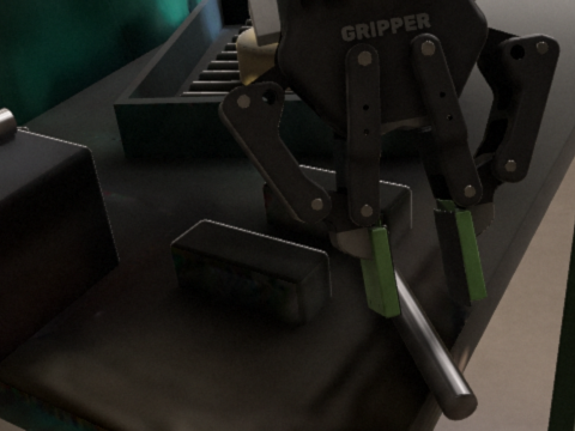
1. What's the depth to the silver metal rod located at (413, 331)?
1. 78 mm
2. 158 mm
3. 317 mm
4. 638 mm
3
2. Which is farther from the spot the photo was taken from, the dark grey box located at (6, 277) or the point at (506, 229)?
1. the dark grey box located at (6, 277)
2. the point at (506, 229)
2
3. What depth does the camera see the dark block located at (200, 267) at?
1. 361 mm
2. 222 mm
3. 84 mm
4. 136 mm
1
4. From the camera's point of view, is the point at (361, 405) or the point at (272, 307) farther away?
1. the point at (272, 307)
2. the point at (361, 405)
1
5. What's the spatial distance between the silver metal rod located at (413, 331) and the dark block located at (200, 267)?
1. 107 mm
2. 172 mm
1
